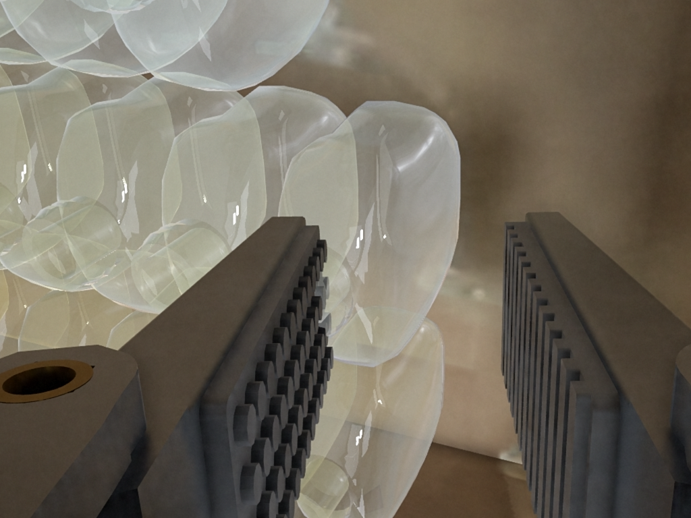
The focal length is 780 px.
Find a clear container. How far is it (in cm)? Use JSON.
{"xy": [386, 243], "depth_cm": 10.8}
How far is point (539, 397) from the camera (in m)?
0.07
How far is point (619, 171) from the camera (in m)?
0.13
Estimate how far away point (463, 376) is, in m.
0.16
